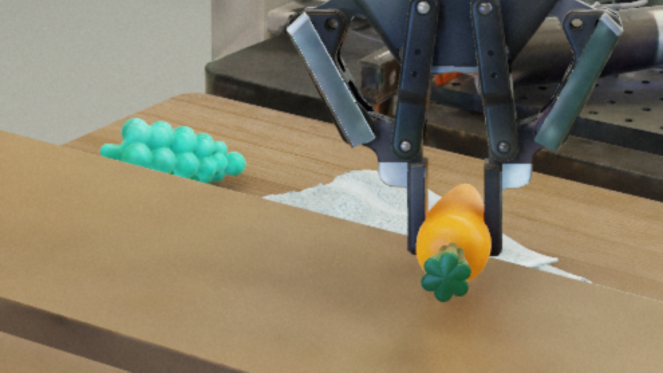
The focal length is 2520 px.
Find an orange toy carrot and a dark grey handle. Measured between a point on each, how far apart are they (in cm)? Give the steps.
Orange toy carrot: at (454, 263), depth: about 97.5 cm
Dark grey handle: at (640, 51), depth: about 162.1 cm
Gap in the image plane: about 12.3 cm
Depth gap = 162.1 - 97.5 = 64.6 cm
Total distance = sqrt(gap in the image plane^2 + depth gap^2) = sqrt(12.3^2 + 64.6^2) = 65.8 cm
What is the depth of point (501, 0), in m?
1.01
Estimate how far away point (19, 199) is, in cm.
113.2
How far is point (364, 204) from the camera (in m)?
1.42
